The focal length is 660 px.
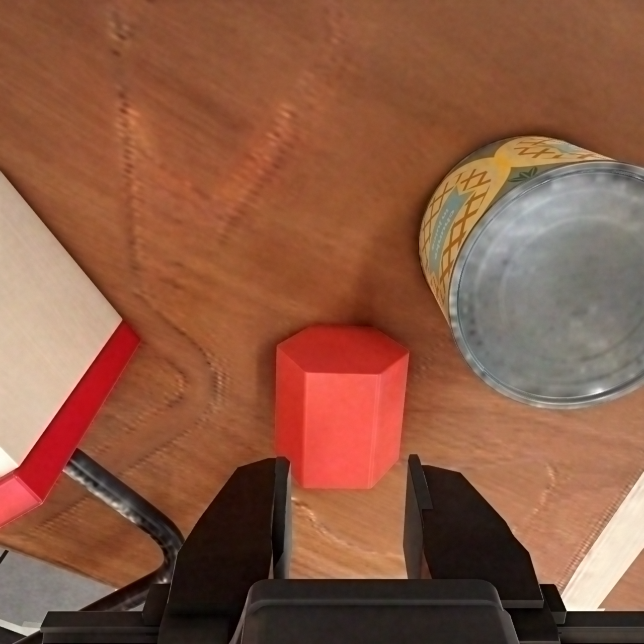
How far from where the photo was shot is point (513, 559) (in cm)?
10.3

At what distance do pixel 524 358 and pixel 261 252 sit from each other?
0.294 feet

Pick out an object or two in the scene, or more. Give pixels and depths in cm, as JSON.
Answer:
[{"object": "red hexagonal block", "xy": [341, 444], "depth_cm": 19.7}]

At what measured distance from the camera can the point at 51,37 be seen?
188 millimetres

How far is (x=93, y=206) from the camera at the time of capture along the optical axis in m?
0.207

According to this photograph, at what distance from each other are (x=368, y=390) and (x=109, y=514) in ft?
0.411

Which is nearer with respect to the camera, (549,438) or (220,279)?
(220,279)

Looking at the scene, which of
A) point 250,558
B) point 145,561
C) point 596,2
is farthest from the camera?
point 145,561

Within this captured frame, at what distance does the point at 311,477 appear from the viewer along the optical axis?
0.201 m

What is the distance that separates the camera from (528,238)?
0.159 meters

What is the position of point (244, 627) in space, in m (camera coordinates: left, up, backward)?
(0.008, -0.032, -0.069)

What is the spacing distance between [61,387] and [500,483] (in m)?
0.162

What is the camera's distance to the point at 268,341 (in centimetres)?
22.5

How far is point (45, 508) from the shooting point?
0.251 metres

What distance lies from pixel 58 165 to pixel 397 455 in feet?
0.465

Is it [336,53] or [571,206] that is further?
[336,53]

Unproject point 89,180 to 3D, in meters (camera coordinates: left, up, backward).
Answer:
(0.072, 0.044, -0.204)

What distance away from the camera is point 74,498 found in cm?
24.9
